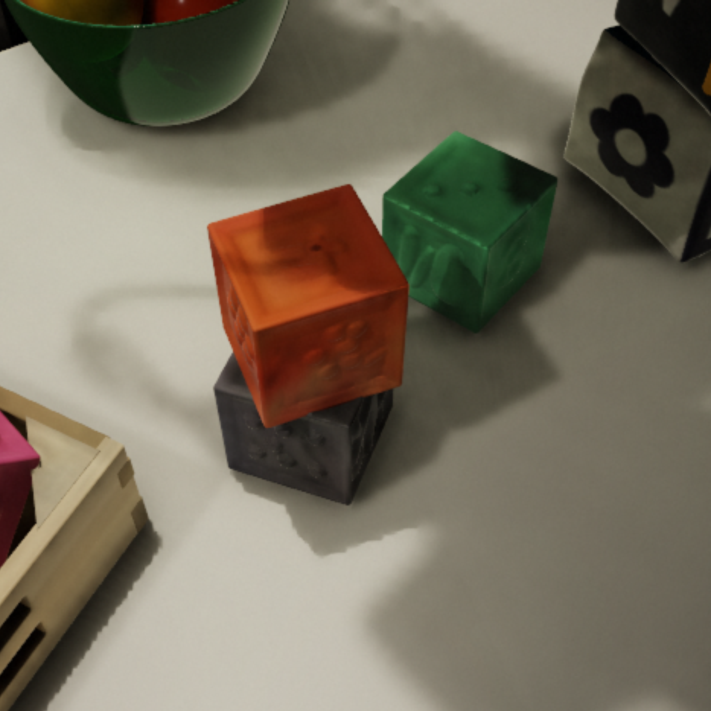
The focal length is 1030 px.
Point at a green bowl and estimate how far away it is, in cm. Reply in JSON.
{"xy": [93, 60], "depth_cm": 48.4}
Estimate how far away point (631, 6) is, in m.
0.429
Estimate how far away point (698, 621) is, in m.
0.378
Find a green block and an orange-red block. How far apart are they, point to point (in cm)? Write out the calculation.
Green block: pixel (451, 200), depth ≈ 43.5 cm
Orange-red block: pixel (331, 279), depth ≈ 33.9 cm
Difference across the image ≈ 7.2 cm
Depth difference = 43.5 - 33.9 = 9.6 cm
Total distance = √(difference across the image² + depth difference²) = √(7.2² + 9.6²) = 12.0 cm
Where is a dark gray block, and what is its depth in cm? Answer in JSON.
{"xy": [317, 449], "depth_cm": 39.0}
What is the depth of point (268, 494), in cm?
41.7
